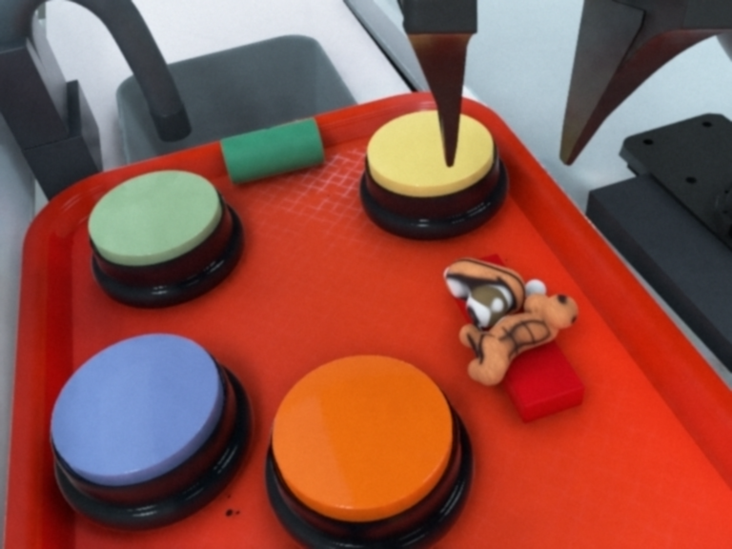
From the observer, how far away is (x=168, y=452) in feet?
0.901

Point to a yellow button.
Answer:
(416,198)

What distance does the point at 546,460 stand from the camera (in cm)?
29.3

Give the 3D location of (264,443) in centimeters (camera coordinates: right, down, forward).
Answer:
(-4.5, 7.5, 31.4)

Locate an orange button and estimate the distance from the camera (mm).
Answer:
[341, 477], 257 mm

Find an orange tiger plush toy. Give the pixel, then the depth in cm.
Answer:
(468, 281), 32.6 cm

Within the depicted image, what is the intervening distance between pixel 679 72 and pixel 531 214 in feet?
0.749

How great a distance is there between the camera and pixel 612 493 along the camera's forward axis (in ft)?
0.921

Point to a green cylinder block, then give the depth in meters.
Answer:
(261, 148), 0.429 meters

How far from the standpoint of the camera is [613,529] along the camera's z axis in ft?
0.888

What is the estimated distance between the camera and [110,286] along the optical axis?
1.236 feet

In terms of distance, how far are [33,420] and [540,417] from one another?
227 millimetres

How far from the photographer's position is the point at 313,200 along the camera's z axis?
0.429 metres

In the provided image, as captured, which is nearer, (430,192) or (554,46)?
(430,192)

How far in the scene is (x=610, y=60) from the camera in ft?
0.828

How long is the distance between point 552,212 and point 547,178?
25 mm

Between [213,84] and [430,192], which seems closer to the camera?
[430,192]

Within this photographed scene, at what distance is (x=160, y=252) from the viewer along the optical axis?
0.360 metres

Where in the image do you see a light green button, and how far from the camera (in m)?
(134, 228), 0.368 m

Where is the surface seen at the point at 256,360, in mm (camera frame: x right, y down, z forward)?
(-54, 42, 347)

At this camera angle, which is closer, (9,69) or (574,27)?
(9,69)

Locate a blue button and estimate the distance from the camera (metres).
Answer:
(132, 463), 0.272 metres

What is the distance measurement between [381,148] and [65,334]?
197 millimetres
